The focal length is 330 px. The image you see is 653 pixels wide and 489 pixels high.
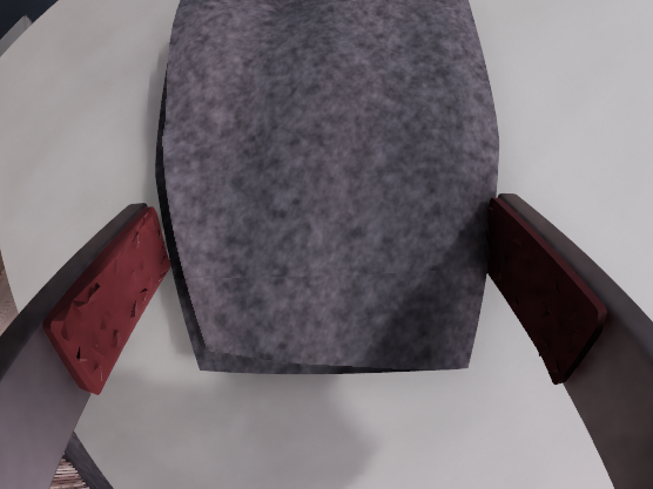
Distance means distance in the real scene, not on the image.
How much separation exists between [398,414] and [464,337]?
0.04 meters

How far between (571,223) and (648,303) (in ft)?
0.20

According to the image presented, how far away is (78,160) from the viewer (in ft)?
0.34

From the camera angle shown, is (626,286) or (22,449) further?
(626,286)

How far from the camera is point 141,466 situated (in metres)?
0.09

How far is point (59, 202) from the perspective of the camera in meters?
0.10

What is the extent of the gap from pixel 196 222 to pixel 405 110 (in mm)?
55

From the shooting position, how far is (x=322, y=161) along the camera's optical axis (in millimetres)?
72

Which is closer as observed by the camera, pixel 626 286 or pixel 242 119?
pixel 242 119

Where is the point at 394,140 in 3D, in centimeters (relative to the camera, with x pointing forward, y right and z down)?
(7.4, 1.6, -2.4)

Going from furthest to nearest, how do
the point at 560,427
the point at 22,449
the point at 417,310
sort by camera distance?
1. the point at 560,427
2. the point at 417,310
3. the point at 22,449

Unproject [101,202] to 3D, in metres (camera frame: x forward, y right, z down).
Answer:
(0.103, -0.083, -0.015)

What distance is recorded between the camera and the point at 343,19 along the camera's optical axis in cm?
7.8

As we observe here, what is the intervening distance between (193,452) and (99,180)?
0.343 ft

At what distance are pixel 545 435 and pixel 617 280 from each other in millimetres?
66

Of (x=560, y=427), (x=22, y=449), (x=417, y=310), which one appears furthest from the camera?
(x=560, y=427)

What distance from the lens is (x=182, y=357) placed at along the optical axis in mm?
98

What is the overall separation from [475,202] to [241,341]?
0.199 feet

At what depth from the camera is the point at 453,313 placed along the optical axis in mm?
67

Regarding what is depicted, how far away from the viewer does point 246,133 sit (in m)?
0.08

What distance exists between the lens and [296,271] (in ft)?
0.23

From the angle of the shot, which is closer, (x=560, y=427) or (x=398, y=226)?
(x=398, y=226)

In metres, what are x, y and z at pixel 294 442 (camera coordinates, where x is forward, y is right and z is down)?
(0.095, -0.011, 0.064)
